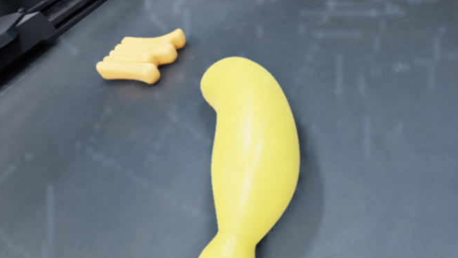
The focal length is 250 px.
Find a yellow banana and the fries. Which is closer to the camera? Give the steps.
Yellow banana: pixel (264, 163), depth ~ 6.9 cm
Fries: pixel (132, 66), depth ~ 17.4 cm
Depths: 6.9 < 17.4
Closer: yellow banana
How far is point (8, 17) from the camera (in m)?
0.320
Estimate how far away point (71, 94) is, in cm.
20.5
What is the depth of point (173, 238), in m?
0.093
